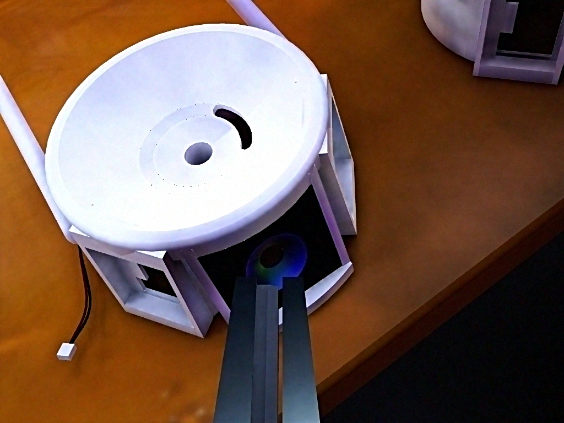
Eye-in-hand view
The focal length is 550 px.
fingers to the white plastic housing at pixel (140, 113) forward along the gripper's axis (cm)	10.3
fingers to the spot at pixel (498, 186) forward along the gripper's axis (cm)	8.8
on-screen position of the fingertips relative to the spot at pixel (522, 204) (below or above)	below
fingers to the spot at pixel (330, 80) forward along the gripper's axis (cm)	15.6
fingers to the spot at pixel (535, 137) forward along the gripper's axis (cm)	10.8
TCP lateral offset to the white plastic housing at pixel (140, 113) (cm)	left 5.0
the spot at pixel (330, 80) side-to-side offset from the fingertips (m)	right 0.024
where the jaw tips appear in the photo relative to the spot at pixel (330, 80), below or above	below
